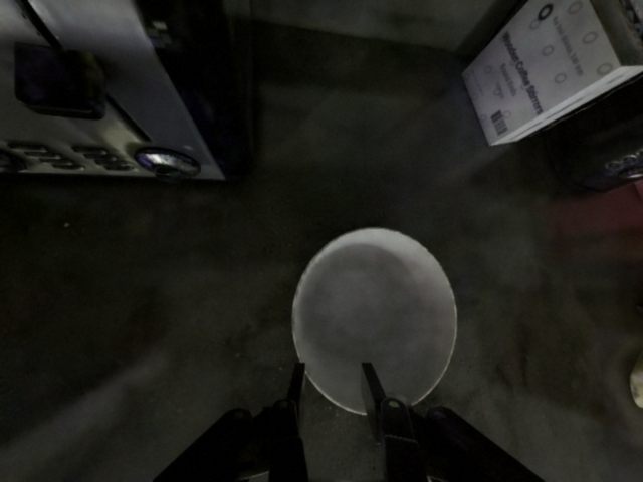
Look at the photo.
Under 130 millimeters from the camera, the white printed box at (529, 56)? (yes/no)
no
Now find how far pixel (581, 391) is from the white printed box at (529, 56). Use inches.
19.7
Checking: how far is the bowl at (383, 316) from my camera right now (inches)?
10.2
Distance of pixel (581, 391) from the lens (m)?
0.311
